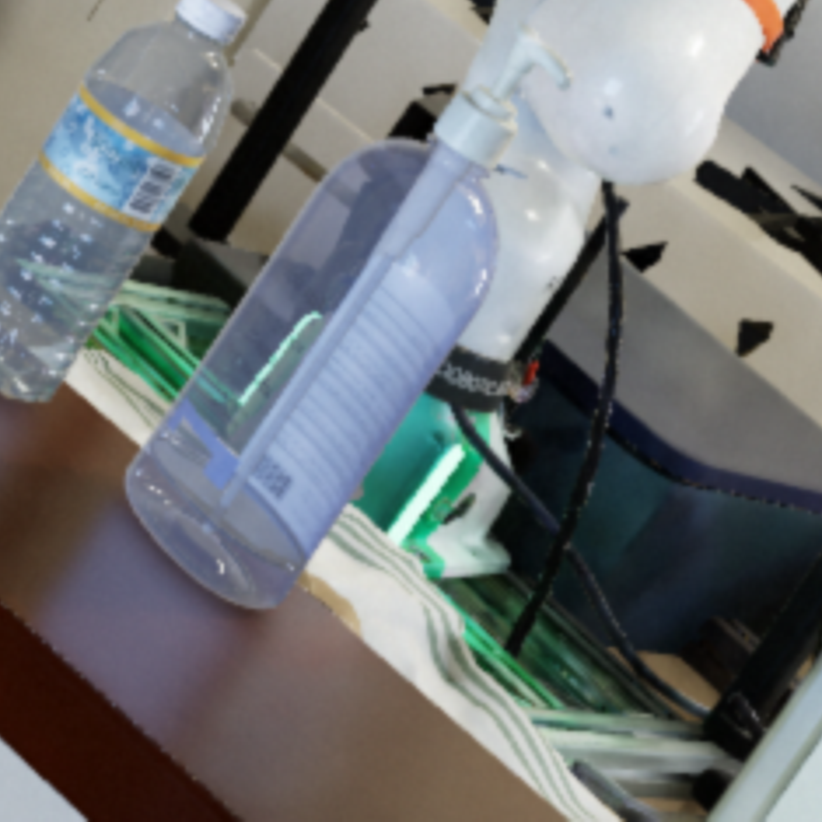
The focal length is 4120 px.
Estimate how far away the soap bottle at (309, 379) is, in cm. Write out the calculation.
Real span ≈ 21.0 cm
Edge pixels: (182, 569), (461, 154)
Apparent span = sqrt((461 - 182)^2 + (569 - 154)^2) = 500 px
Depth = focal length * real span / apparent span = 4120 * 21.0 / 500 = 173.0 cm
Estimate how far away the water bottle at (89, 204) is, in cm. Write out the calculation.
Real span ≈ 6.3 cm
Edge pixels: (28, 165), (150, 244)
Apparent span = sqrt((150 - 28)^2 + (244 - 165)^2) = 145 px
Depth = focal length * real span / apparent span = 4120 * 6.3 / 145 = 179.0 cm
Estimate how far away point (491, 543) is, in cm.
269.1
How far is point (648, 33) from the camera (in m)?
2.443
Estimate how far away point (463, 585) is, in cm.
270.5
